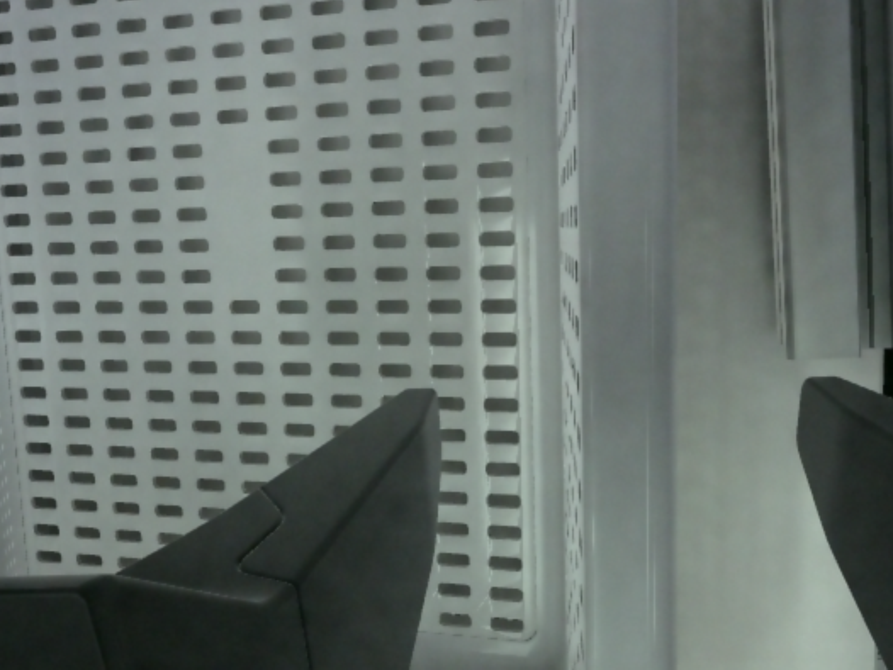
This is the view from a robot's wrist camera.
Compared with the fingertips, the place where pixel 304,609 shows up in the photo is lower.
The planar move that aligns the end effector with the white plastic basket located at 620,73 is 0.002m right and 0.041m up.
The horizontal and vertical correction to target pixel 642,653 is 0.007m right and 0.047m down.
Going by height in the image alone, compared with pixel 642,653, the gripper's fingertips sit higher.
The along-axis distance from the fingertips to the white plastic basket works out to 0.033m.
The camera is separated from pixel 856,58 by 0.194m.
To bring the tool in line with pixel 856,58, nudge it right.
